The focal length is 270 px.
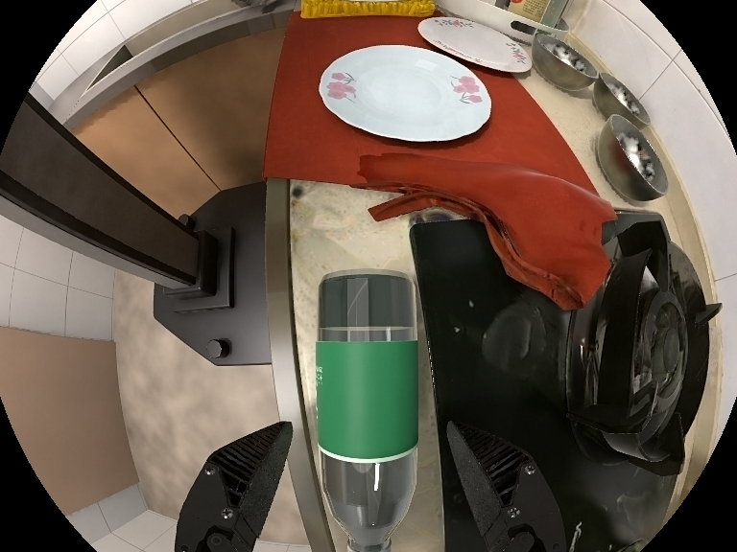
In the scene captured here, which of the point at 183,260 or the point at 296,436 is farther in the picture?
the point at 183,260

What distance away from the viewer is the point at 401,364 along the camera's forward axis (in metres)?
0.121

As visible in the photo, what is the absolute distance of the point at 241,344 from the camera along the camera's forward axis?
0.672 meters

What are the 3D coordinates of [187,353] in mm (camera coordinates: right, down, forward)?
(-786, 336, 943)

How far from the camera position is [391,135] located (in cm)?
19.3

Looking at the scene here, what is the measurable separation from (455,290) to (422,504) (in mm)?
163

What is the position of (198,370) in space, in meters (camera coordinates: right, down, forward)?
(-0.725, 0.402, 0.927)

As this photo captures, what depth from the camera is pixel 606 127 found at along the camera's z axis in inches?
7.02

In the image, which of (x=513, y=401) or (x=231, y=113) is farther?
(x=231, y=113)

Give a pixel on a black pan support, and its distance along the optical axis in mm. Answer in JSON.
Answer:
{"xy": [644, 242], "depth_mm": 131}

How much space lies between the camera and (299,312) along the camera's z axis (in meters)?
0.178

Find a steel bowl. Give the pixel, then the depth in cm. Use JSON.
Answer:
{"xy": [626, 164], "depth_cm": 16.6}

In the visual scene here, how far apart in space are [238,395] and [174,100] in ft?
3.400

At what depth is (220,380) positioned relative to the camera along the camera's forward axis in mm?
921

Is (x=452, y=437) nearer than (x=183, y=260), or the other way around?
(x=452, y=437)

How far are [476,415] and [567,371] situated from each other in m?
0.083

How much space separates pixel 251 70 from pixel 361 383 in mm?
677

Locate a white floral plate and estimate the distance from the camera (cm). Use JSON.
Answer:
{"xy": [477, 45], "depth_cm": 26.2}

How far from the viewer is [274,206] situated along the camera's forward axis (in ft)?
0.649

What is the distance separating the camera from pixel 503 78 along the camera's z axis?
0.245m

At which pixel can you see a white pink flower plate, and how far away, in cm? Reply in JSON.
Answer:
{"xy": [385, 88], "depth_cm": 22.5}
